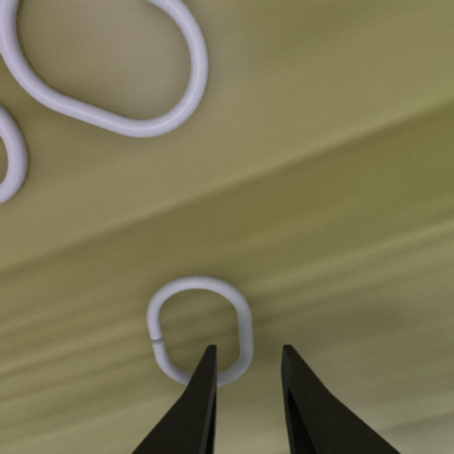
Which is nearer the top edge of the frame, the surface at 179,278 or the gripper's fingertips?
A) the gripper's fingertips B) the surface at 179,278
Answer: B) the surface at 179,278
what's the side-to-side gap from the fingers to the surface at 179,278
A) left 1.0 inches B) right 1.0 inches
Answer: A) left 1.0 inches
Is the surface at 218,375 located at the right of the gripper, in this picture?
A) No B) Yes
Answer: A) No
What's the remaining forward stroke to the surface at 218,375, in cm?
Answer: 0.5 centimeters.
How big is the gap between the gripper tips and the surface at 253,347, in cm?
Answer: 0.5 centimeters.
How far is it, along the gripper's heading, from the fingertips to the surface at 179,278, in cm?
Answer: 0.5 centimeters.
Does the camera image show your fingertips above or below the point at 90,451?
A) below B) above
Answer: B) above
